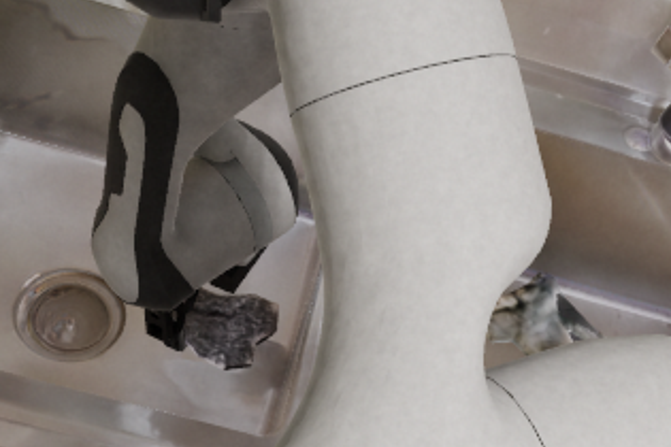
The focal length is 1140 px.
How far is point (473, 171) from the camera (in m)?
0.489
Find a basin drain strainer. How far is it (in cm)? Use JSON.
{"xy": [77, 330], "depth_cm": 123.2}
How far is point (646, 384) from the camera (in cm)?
53.4
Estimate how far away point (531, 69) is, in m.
1.171
